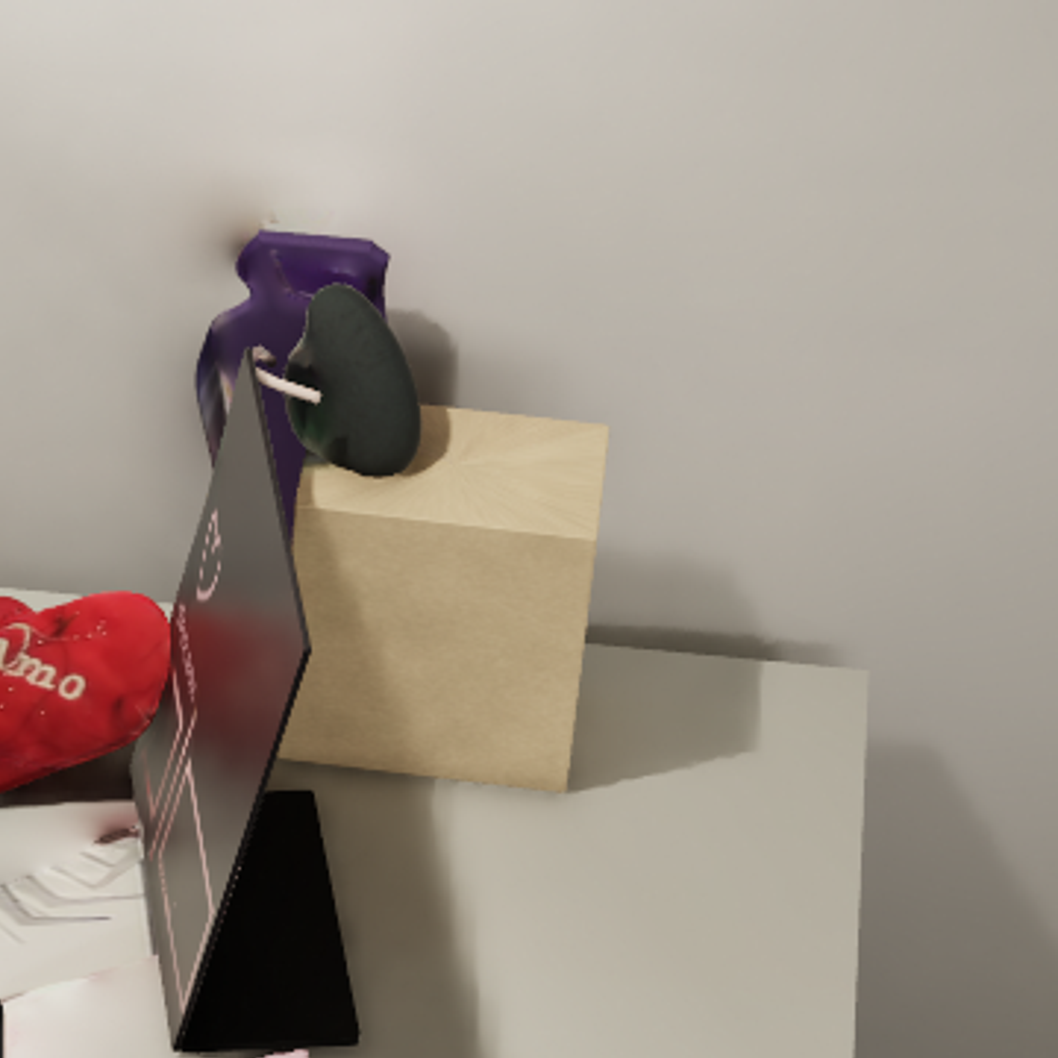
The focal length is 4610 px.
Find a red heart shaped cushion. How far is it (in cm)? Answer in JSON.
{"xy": [39, 712], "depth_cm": 215.7}
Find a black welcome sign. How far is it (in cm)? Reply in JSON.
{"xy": [230, 927], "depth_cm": 210.8}
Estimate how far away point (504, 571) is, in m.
2.110
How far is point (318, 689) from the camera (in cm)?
217.3
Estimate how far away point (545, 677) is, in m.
2.146
